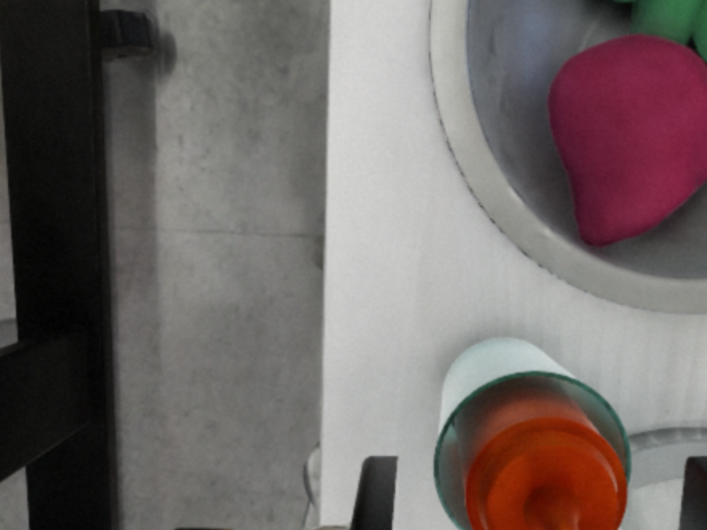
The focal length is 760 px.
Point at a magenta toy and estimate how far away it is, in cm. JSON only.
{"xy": [622, 129], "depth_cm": 23.7}
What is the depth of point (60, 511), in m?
0.636
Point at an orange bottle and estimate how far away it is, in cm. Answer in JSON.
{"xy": [527, 513], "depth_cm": 15.2}
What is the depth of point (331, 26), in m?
0.224
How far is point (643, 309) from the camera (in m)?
0.238
